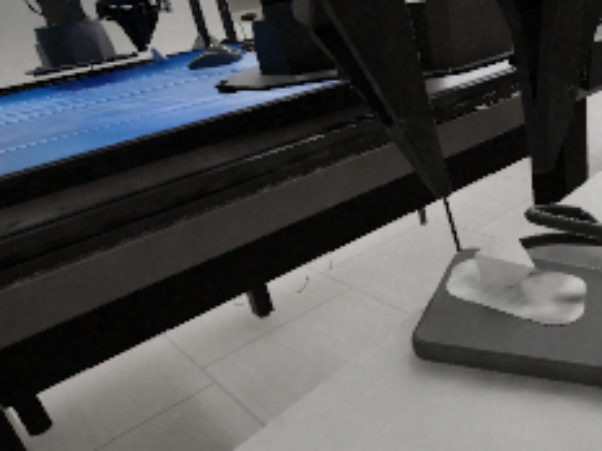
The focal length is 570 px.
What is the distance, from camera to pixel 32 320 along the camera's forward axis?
0.32 metres

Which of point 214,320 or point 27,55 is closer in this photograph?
point 27,55

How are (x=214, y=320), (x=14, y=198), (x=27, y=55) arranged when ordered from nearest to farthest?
1. (x=14, y=198)
2. (x=27, y=55)
3. (x=214, y=320)

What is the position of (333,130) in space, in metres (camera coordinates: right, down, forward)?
(0.025, -0.065, 0.400)

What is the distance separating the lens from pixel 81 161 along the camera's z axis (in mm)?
487

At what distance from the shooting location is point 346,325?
1595 millimetres

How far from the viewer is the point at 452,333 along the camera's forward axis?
19.1 cm

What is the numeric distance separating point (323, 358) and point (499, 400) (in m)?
1.34

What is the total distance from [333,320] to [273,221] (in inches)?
50.80

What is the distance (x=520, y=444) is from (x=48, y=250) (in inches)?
10.42

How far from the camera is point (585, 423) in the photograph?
148mm

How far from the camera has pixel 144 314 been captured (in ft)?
1.36

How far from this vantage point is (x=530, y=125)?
20.2 cm

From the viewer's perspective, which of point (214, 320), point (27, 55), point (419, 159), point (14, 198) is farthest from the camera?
point (214, 320)

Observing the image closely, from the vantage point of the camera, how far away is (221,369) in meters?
1.56

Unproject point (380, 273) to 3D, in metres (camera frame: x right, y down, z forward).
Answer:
(0.263, 0.156, 1.832)

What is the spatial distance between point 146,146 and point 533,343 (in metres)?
0.40

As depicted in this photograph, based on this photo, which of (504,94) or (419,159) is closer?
(419,159)

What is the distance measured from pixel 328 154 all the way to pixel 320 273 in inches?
61.26

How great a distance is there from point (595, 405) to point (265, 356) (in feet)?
4.74

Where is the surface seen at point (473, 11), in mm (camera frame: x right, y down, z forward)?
(118, -146, 379)

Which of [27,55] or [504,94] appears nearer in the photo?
[504,94]

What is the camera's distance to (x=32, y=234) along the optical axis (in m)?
0.32
